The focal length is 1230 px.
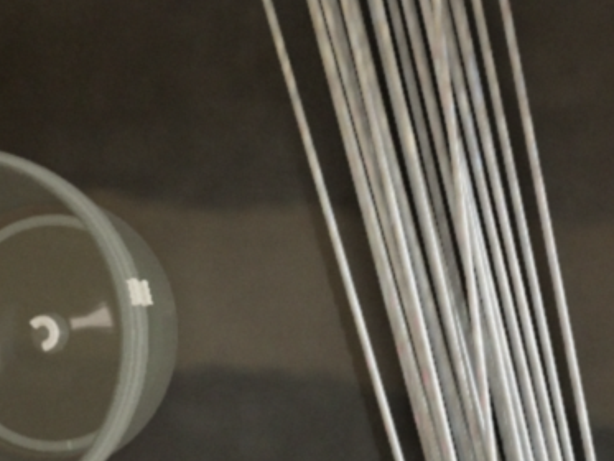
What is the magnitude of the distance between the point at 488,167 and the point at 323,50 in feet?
0.15

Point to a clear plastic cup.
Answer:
(12, 287)

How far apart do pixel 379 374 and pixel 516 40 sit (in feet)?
0.26

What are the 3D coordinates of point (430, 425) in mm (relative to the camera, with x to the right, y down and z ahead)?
(27, 43, 269)

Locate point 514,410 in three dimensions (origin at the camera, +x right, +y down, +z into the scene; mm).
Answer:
(45, 39, 265)

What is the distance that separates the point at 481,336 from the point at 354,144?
0.05 metres

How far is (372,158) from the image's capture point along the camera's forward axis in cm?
27.7

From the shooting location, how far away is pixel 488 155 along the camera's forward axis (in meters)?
0.27

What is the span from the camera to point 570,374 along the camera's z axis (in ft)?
0.87

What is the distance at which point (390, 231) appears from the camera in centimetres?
27.4

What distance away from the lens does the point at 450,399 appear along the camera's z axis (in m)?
0.27

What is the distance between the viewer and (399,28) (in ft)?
0.91

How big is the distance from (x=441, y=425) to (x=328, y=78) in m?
0.08

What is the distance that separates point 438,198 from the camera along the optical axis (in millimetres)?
273

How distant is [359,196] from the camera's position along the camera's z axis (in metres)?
0.28
